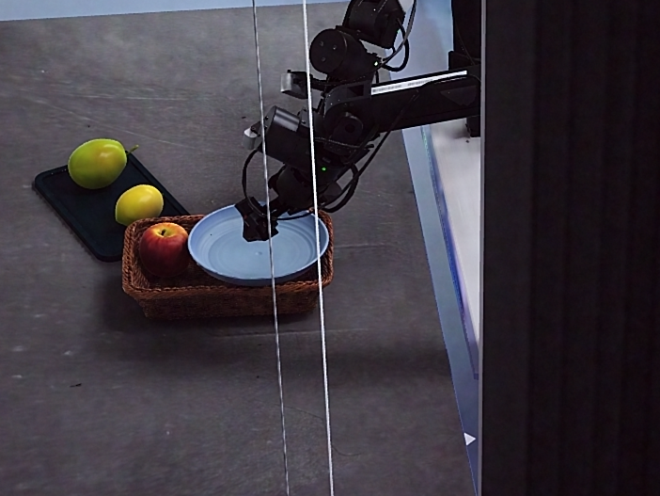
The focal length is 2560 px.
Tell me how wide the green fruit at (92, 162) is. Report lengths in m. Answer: The real width of the green fruit at (92, 162) is roughly 0.07 metres.
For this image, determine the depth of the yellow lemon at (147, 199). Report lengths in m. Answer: From the lens, the yellow lemon at (147, 199) is about 3.72 metres away.
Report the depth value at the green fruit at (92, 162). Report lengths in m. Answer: Along the camera's viewing axis, the green fruit at (92, 162) is 3.80 metres out.
